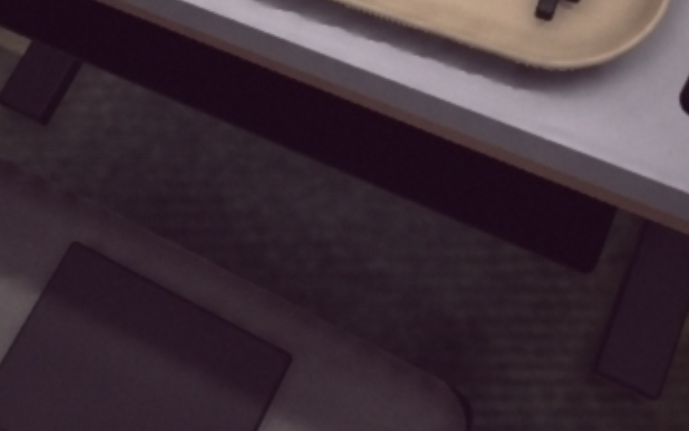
Operator: Find the depth of the point at (672, 131). In centimeters, please. A rough figure will do. Write numbers in words.
Robot: twenty-eight centimetres
Operator: How far from the point at (347, 136) is the point at (672, 131), in centimeters? A rough figure will do. Write numbers in words.
Robot: thirteen centimetres
Operator: depth of the point at (506, 129)
In centimeters, please. A rough figure will do. Write numbers in words.
Robot: twenty-eight centimetres
